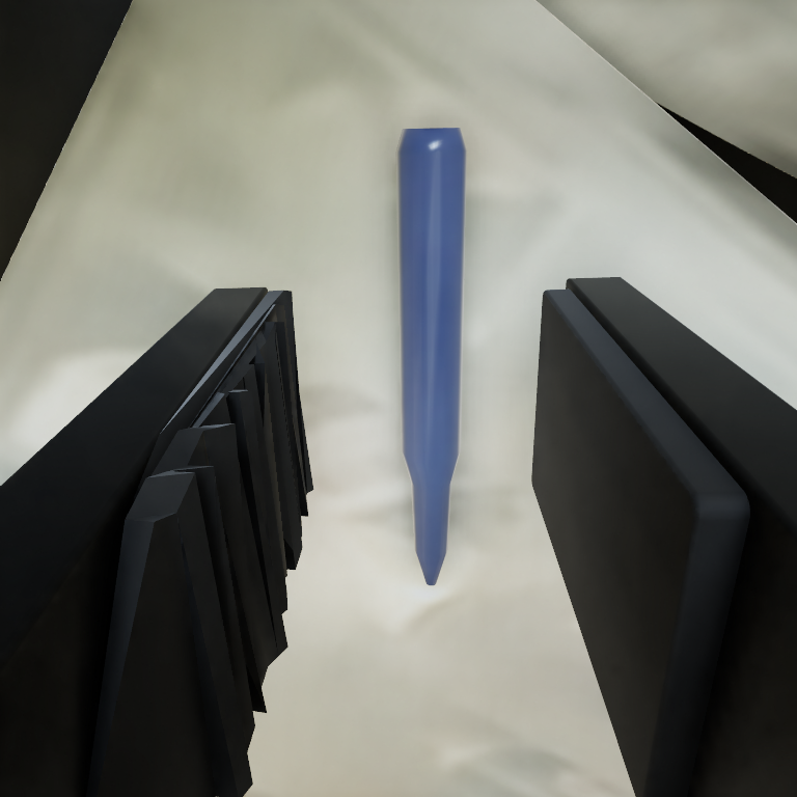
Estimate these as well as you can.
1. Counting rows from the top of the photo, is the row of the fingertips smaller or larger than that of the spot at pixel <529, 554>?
The row number is smaller for the fingertips.
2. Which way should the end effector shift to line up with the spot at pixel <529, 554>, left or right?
From what I can see, right.
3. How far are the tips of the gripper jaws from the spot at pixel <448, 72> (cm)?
It's 4.7 cm.
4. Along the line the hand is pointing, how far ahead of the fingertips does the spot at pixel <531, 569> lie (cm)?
2.4 cm from the fingertips.
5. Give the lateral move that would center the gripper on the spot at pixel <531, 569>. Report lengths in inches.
It comes to 0.9 in right.
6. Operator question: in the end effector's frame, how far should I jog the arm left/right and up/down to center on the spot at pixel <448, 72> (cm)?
It's 0.4 cm right and 3.8 cm up.
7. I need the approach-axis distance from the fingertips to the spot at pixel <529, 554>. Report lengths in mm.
Around 25 mm to go.
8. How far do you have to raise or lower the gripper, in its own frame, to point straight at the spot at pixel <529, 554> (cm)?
It's 4.4 cm down.
